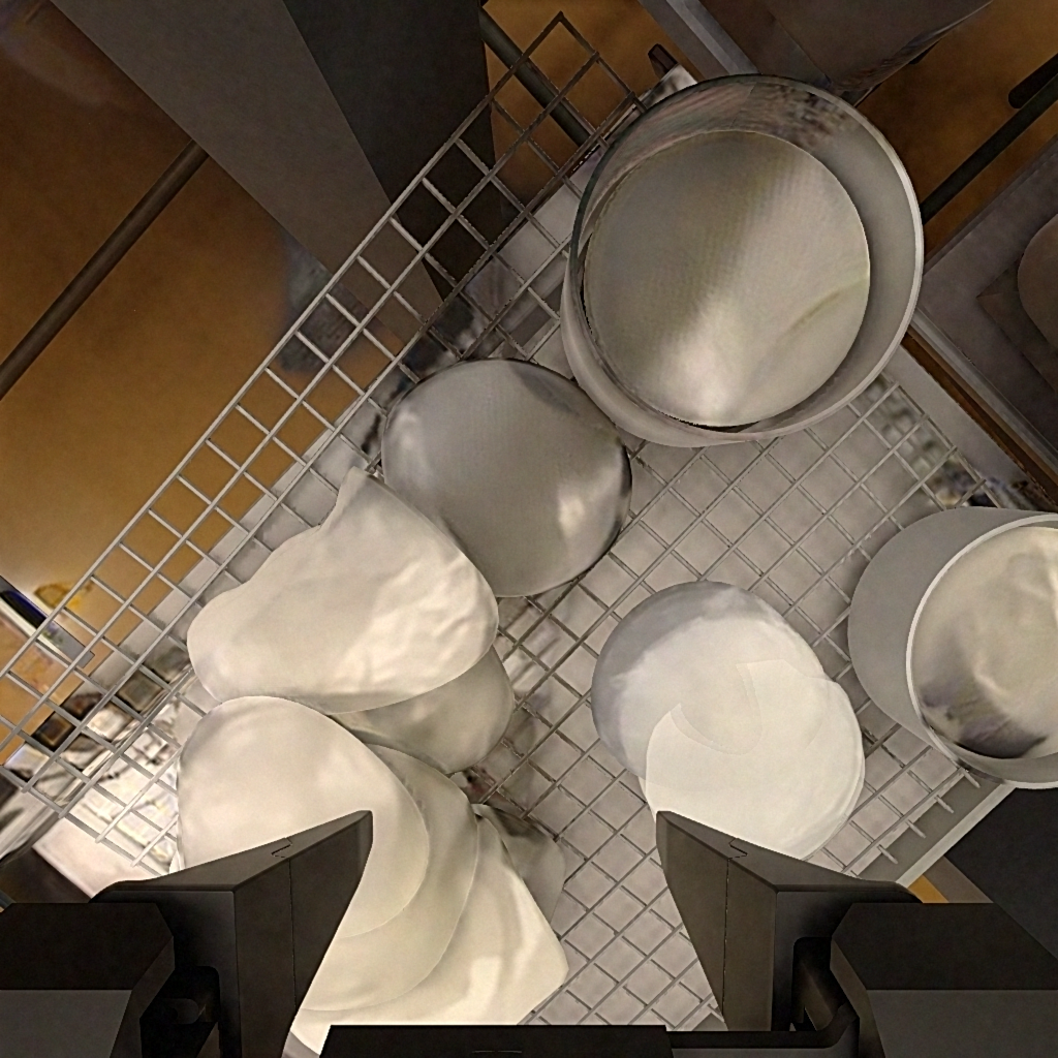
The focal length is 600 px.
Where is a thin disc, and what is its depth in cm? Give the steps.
Location: (756, 789)
Edge pixels: (656, 725), (864, 777)
Size in pixels = √((864 - 656)² + (777 - 725)²) = 214 px
True size ≈ 12.8 cm
Depth = focal length · true size / size in pixels = 600 · 12.8 / 214 = 35.9 cm
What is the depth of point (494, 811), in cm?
35.0
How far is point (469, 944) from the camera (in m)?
0.32
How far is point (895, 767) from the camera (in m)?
0.39
